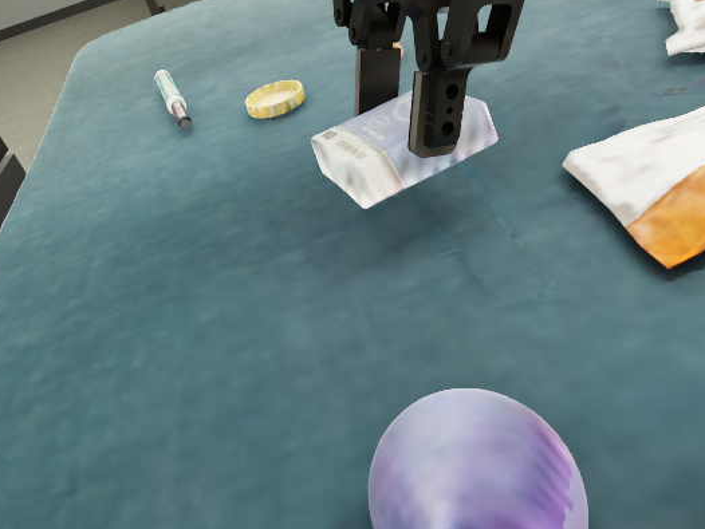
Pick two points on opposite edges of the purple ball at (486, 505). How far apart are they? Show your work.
Actual size ~ 5.4 cm
Endpoints: (368, 505), (587, 505)
Apparent size = 587 - 368 = 219 px
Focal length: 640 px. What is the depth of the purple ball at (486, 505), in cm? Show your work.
Distance from the camera = focal length * actual size / apparent size = 640 * 5.4 / 219 = 15.8 cm
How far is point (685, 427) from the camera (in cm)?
20.7
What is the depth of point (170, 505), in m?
0.239
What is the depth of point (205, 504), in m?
0.235
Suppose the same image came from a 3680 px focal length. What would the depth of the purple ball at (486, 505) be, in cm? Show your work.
Distance from the camera = focal length * actual size / apparent size = 3680 * 5.4 / 219 = 90.7 cm
